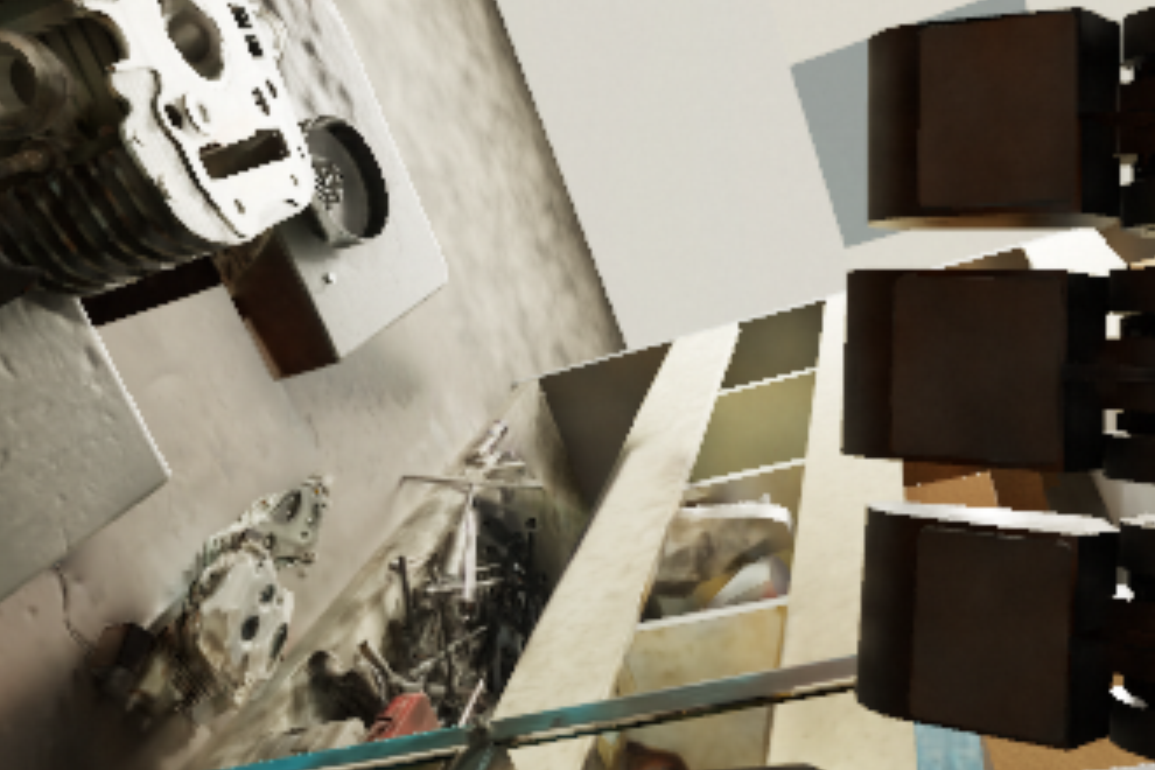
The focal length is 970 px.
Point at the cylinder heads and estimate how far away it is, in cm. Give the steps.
Location: (215, 659)
Endpoints: (185, 597), (272, 675)
Size in pixels = √((272 − 185)² + (675 − 597)²) = 117 px
Physical size ≈ 13.9 cm
Distance from the camera = focal length × physical size ÷ size in pixels = 970 × 13.9 ÷ 117 = 115.2 cm
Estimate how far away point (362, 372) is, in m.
1.640
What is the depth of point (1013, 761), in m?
0.781
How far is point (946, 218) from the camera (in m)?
0.141
